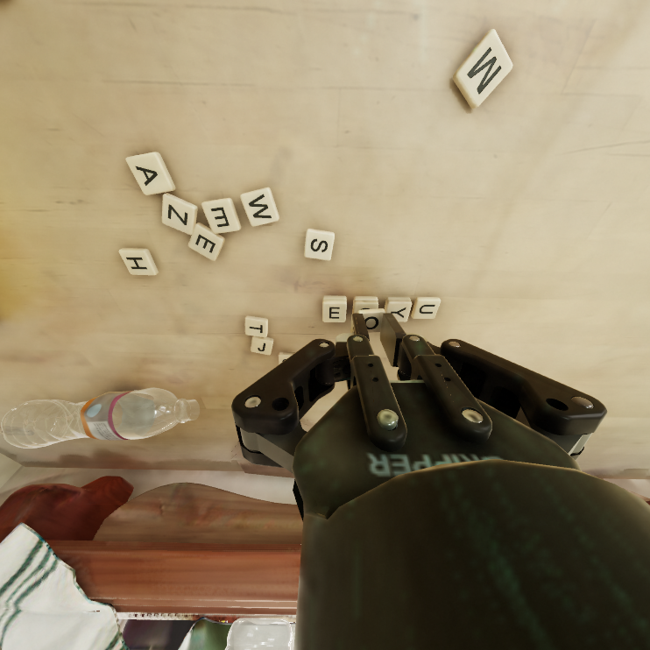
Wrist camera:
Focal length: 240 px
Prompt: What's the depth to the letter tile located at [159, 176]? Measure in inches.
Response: Around 5.4 inches.

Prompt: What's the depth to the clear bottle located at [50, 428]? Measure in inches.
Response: Around 9.6 inches.

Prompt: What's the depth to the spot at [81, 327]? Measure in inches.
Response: Around 8.4 inches.

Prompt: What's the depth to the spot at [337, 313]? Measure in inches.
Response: Around 7.4 inches.

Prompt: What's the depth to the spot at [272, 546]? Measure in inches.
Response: Around 9.7 inches.

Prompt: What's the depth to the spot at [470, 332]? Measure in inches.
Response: Around 8.3 inches.

